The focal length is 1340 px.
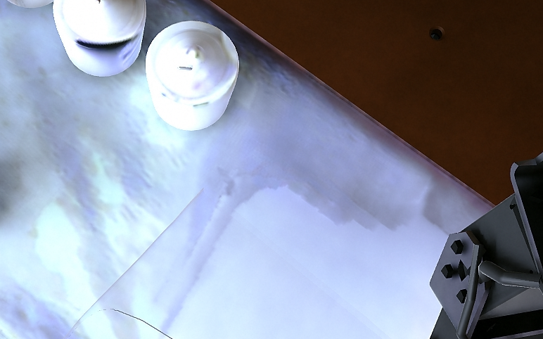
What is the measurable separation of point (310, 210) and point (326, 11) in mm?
485

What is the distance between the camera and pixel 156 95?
56.0 cm

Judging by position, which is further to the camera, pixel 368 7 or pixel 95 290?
pixel 368 7

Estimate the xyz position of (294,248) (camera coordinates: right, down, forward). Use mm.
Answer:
(10, 34, 580)

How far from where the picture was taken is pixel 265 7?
3.432ft

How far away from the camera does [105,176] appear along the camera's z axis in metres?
0.58

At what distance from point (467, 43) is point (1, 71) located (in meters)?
0.54

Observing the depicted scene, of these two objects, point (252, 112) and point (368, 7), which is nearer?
point (252, 112)

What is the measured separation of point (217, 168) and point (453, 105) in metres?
0.48

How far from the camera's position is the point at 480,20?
105.7 centimetres

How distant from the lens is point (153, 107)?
0.59 m

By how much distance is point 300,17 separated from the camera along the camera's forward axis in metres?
1.05

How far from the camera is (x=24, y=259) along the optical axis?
567 mm

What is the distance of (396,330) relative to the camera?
1.880 feet

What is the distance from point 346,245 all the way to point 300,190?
0.03 meters

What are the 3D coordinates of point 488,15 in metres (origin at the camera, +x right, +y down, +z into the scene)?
(0.171, -0.121, 1.059)

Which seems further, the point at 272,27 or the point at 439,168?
the point at 272,27
